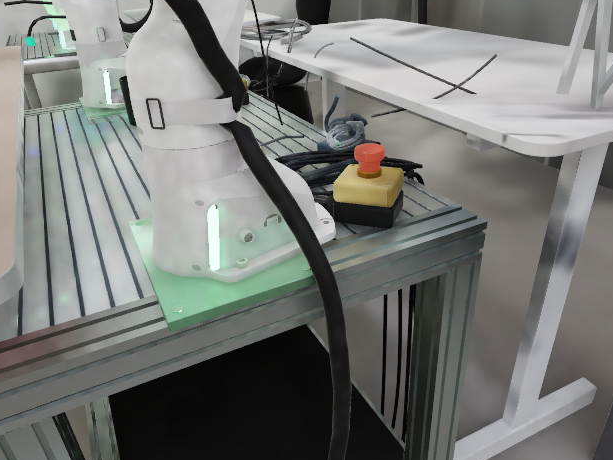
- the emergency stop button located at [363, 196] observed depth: 0.62 m.
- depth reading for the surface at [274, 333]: 0.56 m.
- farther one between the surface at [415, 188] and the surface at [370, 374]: The surface at [370, 374].
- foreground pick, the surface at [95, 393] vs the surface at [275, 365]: The surface at [95, 393].
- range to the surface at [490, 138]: 0.66 m.
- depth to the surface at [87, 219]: 0.71 m.
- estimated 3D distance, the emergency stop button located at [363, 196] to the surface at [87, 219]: 0.40 m.
